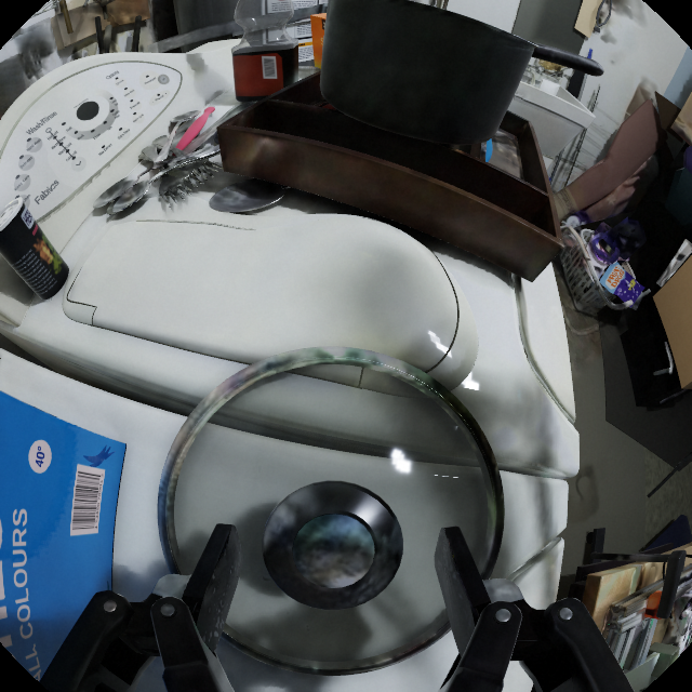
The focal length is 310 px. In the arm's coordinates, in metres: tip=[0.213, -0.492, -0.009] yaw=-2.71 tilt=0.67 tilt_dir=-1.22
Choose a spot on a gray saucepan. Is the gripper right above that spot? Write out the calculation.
Gray saucepan: pixel (476, 80)
Where the gripper would land: (335, 526)
Offset right in the image ≈ 0.093 m
Offset up in the image ≈ 0.262 m
Image right, in the arm's axes = (cos(yaw), sin(yaw)) = (cos(-2.71), sin(-2.71)) = (-0.908, -0.418)
Image up, in the arm's axes = (-sin(yaw), cos(yaw)) = (0.418, -0.908)
Move = offset right * image right + offset up * image up = 0.093 * (-0.908, -0.418) + 0.262 * (0.418, -0.908) = (0.025, -0.277) m
New position = tip + move = (0.213, -0.492) + (0.025, -0.277) = (0.238, -0.769) m
Distance to move = sqrt(0.025^2 + (-0.277)^2) = 0.278 m
Lined up (within 0.02 m)? 0.278 >= 0.02, so no
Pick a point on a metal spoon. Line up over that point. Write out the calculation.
Metal spoon: pixel (252, 199)
Where the gripper would land: (335, 526)
Offset right in the image ≈ -0.076 m
Offset up in the image ≈ 0.240 m
Image right, in the arm's axes = (cos(yaw), sin(yaw)) = (cos(-2.71), sin(-2.71)) = (-0.908, -0.418)
Image up, in the arm's axes = (-sin(yaw), cos(yaw)) = (0.418, -0.908)
Move = offset right * image right + offset up * image up = -0.076 * (-0.908, -0.418) + 0.240 * (0.418, -0.908) = (0.169, -0.186) m
New position = tip + move = (0.213, -0.492) + (0.169, -0.186) = (0.382, -0.678) m
Distance to move = sqrt(0.169^2 + (-0.186)^2) = 0.251 m
Lined up already (within 0.02 m)? 0.251 >= 0.02, so no
